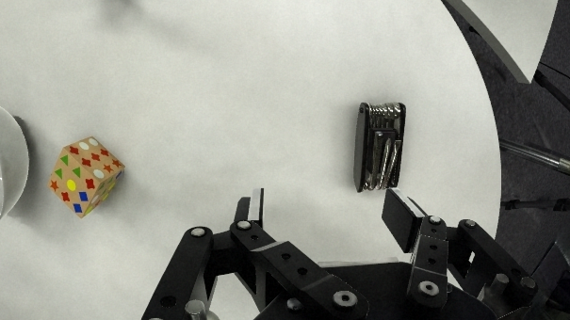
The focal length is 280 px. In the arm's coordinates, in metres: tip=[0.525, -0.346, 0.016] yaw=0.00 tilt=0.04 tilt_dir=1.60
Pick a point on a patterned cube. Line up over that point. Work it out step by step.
Patterned cube: at (89, 186)
Spot straight below the gripper: (301, 152)
Offset right in the picture ≈ -0.200 m
Offset up in the picture ≈ -0.018 m
Picture right, in the arm's axes = (cos(yaw), sin(yaw)) = (cos(0.00), sin(0.00)) = (1.000, 0.000)
Picture up, in the arm's axes = (-sin(yaw), cos(yaw)) = (0.000, 1.000)
Move = offset right × picture right + offset up × picture up = -0.200 × (1.000, 0.000) + (-0.018) × (0.000, 1.000) = (-0.200, -0.018) m
New position = tip + move = (0.525, -0.346) + (-0.200, -0.018) = (0.325, -0.364) m
Length of the move = √((-0.200)² + (-0.018)²) = 0.201 m
Lined up to begin with (within 0.02 m)? 0.201 ≥ 0.02, so no
